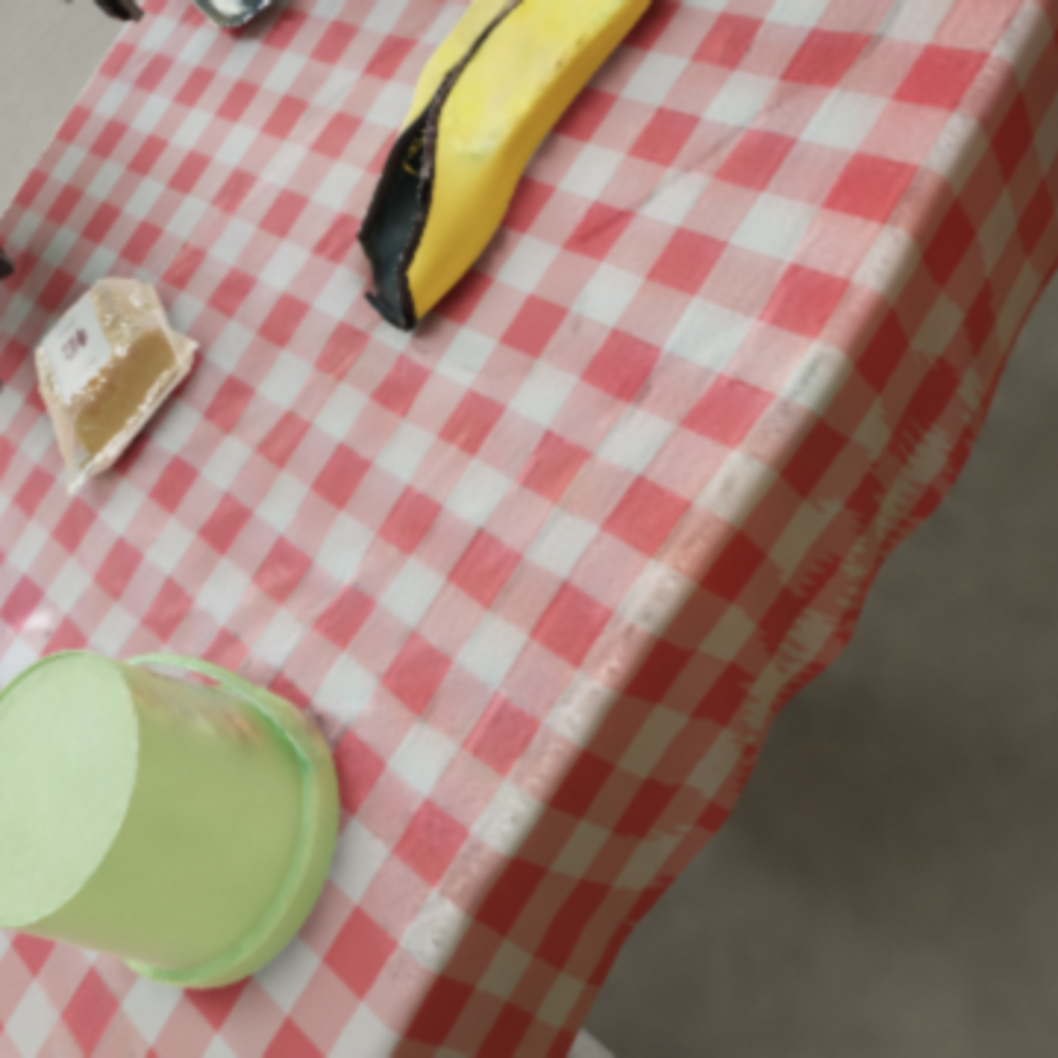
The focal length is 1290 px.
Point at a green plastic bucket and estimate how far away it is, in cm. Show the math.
Position in the image: (60, 833)
Opposite edges: (91, 951), (169, 653)
Size in pixels = sqrt((169 - 91)^2 + (951 - 653)^2) = 308 px
Physical size: about 13.9 cm
Distance from the camera = focal length * physical size / size in pixels = 1290 * 13.9 / 308 = 58.2 cm
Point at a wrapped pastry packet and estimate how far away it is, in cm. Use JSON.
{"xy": [121, 339], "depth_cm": 78.8}
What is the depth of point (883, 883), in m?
1.18
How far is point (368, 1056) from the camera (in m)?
0.56
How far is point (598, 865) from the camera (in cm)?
61.9
